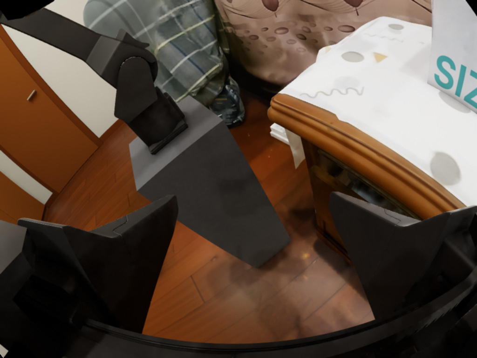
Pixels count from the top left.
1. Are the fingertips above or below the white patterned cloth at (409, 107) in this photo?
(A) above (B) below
(B)
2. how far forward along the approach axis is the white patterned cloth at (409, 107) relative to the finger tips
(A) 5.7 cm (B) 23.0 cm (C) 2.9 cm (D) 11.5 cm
(A)
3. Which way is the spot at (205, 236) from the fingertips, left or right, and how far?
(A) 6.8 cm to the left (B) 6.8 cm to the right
(A)
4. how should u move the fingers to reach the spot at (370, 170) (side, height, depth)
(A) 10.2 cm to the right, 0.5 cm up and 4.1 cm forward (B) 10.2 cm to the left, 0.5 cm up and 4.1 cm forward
(A)
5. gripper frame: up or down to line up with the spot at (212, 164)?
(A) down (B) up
(A)
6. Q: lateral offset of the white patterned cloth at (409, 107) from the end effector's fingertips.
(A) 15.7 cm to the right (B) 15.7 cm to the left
(A)
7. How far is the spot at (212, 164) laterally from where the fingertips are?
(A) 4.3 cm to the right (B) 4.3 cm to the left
(B)
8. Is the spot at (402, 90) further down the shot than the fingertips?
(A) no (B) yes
(A)
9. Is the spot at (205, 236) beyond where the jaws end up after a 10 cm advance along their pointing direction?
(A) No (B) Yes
(B)
